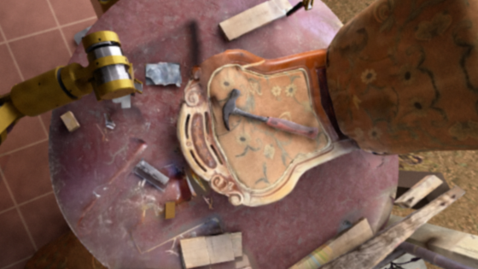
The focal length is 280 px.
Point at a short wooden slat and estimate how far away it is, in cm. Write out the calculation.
Pixel: (227, 244)
Endpoints: (182, 253), (241, 245)
Size in the image = √((241 − 182)² + (253 − 245)²) = 60 px
Real size ≈ 20.3 cm
Distance = focal length × real size / size in the image = 280 × 20.3 / 60 = 94.7 cm
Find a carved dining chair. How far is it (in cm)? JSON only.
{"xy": [439, 26], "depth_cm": 66.2}
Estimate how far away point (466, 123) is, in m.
0.677
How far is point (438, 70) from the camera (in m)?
0.686
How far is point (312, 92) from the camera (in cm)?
101.9
